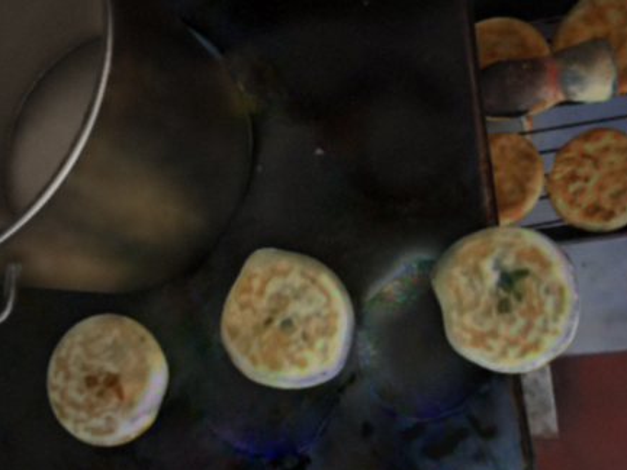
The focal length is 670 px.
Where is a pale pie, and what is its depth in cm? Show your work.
Pixel: (270, 341)
Edge pixels: (271, 387), (304, 255)
Apparent size = √((304 - 271)² + (387 - 255)²) = 136 px
True size ≈ 12.1 cm
Depth = focal length · true size / apparent size = 670 · 12.1 / 136 = 59.6 cm
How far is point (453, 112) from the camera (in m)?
0.605
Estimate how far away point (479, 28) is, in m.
0.807
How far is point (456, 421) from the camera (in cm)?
57.9
